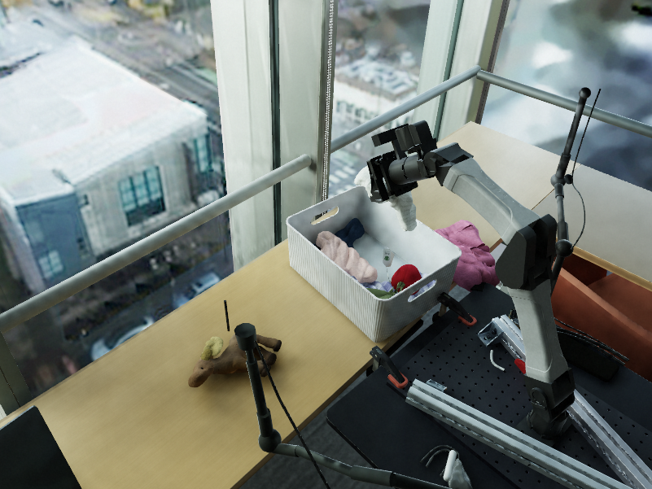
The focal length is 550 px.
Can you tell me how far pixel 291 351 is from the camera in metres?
1.335

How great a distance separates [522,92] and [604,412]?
1.307 meters

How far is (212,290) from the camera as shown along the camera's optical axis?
4.843ft

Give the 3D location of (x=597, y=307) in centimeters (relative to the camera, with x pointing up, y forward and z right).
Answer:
(-16.1, 146.8, 70.0)

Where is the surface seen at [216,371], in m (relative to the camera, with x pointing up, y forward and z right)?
(-0.280, 1.238, -0.245)

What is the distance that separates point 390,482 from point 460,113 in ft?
6.157

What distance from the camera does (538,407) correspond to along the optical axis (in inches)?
43.72

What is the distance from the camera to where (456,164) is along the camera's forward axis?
1071 millimetres

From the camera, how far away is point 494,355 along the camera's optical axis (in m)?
1.323

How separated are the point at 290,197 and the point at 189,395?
0.801m

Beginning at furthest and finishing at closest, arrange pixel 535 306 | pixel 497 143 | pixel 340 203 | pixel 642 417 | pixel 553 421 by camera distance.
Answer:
pixel 497 143 > pixel 340 203 > pixel 642 417 > pixel 553 421 > pixel 535 306

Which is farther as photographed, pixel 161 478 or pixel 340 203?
pixel 340 203

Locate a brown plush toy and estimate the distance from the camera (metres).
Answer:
[213,346], 1.263 metres

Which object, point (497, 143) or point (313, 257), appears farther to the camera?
point (497, 143)

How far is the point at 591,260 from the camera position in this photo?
1665mm

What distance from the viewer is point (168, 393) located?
48.53 inches

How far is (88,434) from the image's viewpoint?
1.150 m

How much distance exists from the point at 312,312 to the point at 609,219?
1032 mm
